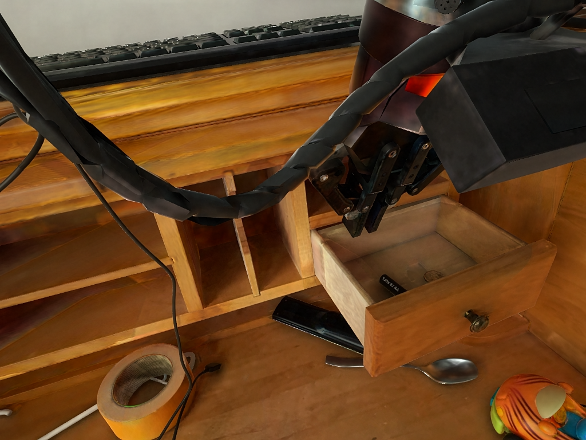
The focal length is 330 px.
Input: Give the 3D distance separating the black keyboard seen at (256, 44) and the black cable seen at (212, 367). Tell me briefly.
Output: Around 43.7 centimeters.
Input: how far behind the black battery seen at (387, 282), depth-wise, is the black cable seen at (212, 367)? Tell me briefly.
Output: About 11.8 centimeters.
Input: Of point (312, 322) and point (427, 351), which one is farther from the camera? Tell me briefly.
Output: Point (312, 322).
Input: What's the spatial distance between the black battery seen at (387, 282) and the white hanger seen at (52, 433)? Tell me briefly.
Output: They're about 49.0 centimeters apart.
